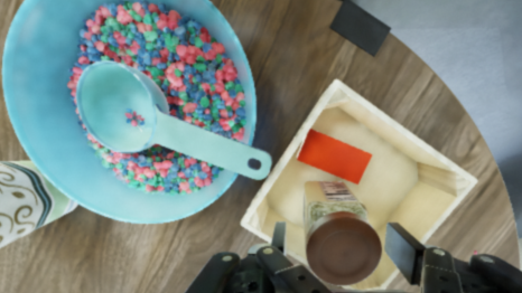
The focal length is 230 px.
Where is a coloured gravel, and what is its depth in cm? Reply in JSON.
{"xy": [167, 68], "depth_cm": 17.9}
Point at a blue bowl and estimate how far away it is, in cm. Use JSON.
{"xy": [45, 49], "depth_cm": 16.9}
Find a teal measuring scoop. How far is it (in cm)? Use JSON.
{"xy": [143, 119], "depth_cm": 19.0}
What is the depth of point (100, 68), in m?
0.160
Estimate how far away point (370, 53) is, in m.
0.211
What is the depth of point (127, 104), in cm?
18.9
